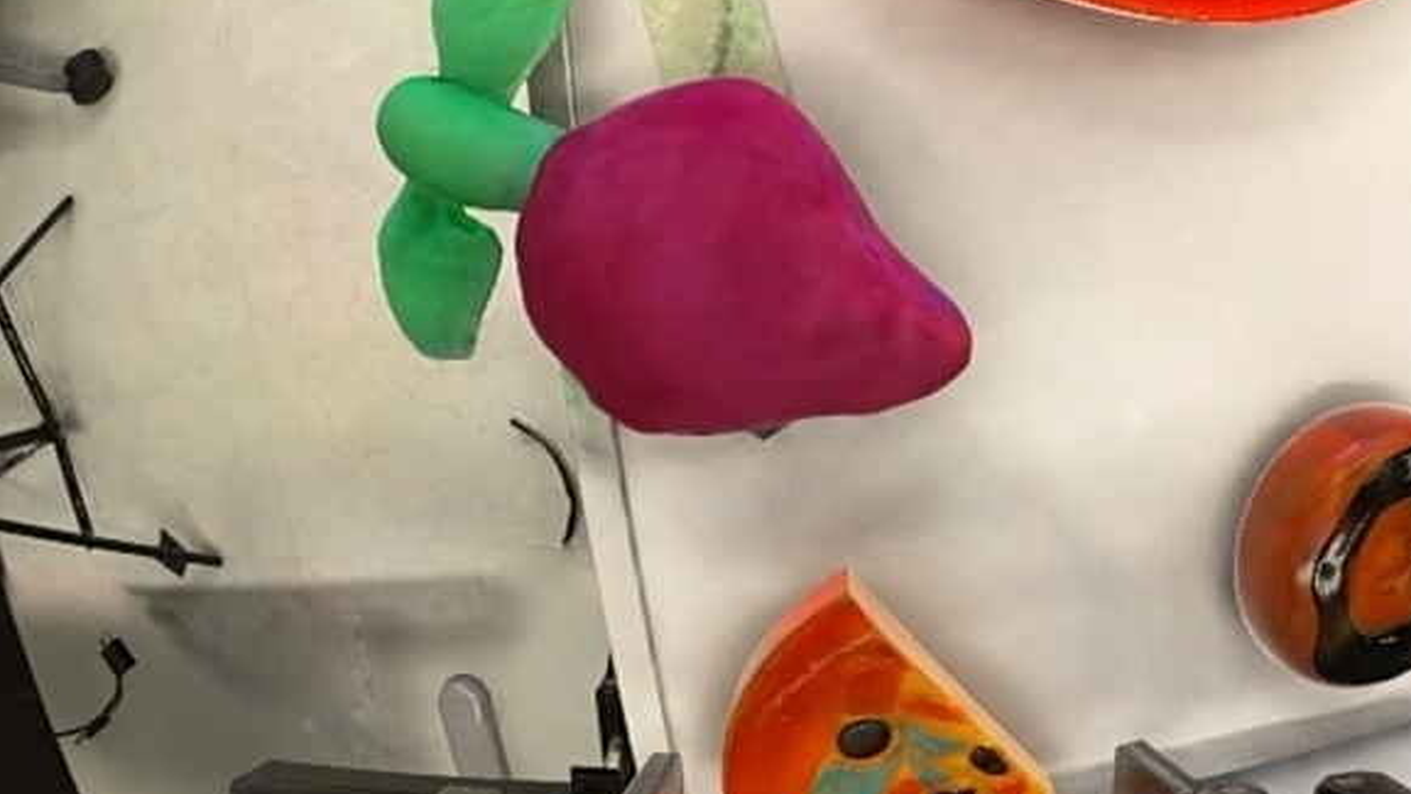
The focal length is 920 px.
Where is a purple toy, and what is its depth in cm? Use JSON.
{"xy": [696, 300], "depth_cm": 12.8}
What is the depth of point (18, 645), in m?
1.038
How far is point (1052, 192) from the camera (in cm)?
17.2
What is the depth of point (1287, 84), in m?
0.169
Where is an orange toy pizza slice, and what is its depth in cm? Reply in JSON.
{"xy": [843, 763], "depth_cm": 17.1}
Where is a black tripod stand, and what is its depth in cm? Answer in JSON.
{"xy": [50, 422], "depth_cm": 94.5}
